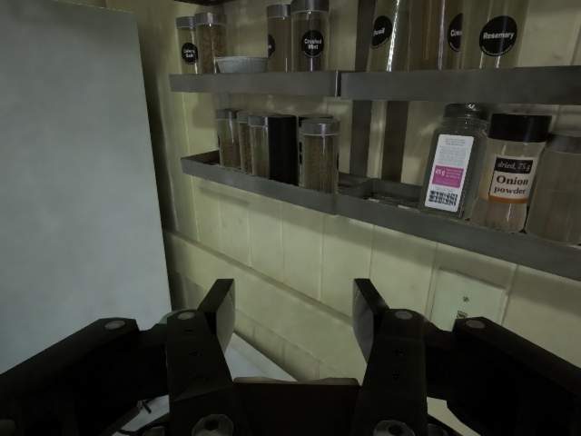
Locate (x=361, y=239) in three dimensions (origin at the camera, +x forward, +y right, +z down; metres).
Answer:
(0.491, 0.099, 0.030)

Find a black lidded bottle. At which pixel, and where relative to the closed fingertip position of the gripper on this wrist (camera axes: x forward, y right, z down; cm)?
(503, 198), offset (15.9, 18.7, -5.3)

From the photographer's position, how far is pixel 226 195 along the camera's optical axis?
0.672m

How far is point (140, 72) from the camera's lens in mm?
633

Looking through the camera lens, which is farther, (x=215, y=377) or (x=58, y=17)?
(x=58, y=17)

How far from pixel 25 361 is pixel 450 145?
1.118 feet

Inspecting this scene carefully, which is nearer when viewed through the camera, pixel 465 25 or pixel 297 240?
pixel 465 25

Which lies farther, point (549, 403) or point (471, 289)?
point (471, 289)

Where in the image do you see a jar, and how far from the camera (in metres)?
(303, 49), 0.406 metres

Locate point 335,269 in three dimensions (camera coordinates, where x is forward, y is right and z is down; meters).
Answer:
(0.539, 0.068, 0.078)

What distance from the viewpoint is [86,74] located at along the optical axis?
0.571 meters

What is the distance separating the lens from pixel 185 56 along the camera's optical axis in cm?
51.7

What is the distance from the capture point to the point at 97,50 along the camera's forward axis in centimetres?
57.5

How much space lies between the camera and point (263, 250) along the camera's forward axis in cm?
64.3

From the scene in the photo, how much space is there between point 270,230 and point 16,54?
448mm

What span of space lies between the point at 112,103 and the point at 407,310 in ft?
2.125

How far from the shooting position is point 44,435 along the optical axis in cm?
8.0

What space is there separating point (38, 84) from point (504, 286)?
0.681 meters

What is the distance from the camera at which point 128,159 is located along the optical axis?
655 millimetres
